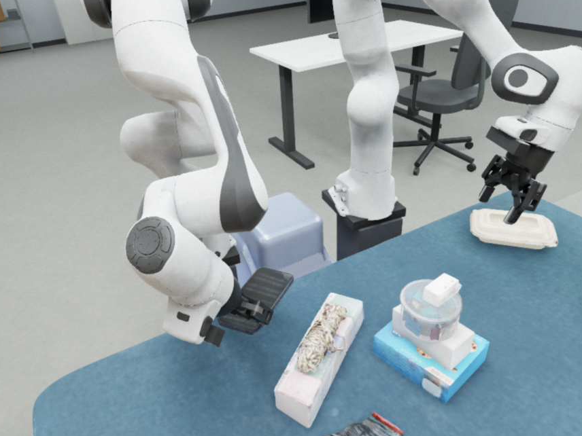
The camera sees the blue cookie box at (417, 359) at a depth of 33 inches.
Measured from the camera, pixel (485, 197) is 40 inches away.
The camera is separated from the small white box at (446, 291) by 32 inches.
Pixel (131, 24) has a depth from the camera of 25 inches.
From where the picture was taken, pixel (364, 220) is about 51 inches away.
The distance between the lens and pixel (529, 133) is 34 inches.
